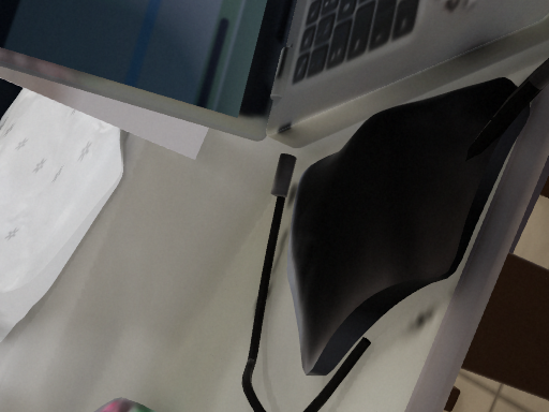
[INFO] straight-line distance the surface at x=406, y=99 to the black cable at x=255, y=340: 14.0 cm.
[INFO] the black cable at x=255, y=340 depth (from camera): 51.5 cm.
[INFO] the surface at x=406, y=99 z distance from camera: 47.7 cm.
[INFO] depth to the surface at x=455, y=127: 41.1 cm.
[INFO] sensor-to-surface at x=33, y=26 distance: 54.7 cm.
